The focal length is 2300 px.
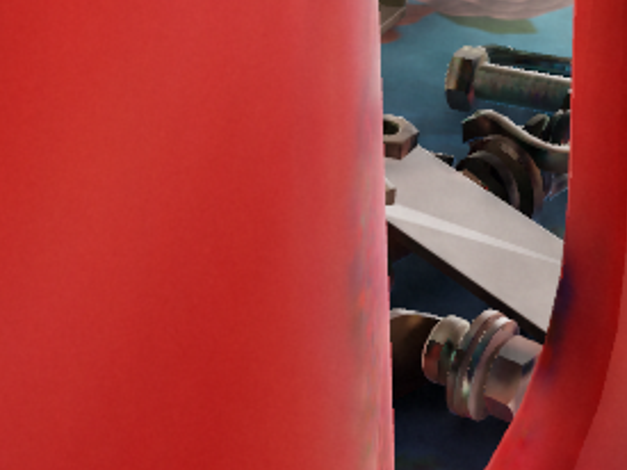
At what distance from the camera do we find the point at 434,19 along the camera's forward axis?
1.720 feet

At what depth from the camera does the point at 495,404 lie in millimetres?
366

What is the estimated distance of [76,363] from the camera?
0.16m

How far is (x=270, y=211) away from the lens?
0.17 meters

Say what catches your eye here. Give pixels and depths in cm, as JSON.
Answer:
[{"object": "curved metal hardware", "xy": [479, 124], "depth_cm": 42.8}, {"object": "large metal bolt", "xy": [463, 78], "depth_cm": 47.1}]

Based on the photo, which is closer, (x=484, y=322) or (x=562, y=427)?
(x=562, y=427)

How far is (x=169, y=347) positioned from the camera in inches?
6.37

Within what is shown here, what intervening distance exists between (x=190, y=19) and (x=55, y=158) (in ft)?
0.04

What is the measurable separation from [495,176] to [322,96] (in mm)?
249

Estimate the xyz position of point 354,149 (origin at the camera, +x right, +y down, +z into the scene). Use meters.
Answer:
(0.003, -0.007, 0.180)

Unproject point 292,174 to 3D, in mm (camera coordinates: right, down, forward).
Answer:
(-2, -4, 169)

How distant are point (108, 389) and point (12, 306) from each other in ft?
0.04

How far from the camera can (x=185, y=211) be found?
0.16 m

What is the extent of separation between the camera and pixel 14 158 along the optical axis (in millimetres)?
147

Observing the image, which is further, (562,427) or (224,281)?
(562,427)

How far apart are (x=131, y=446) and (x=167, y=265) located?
1.3cm

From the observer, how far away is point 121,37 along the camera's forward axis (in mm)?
149
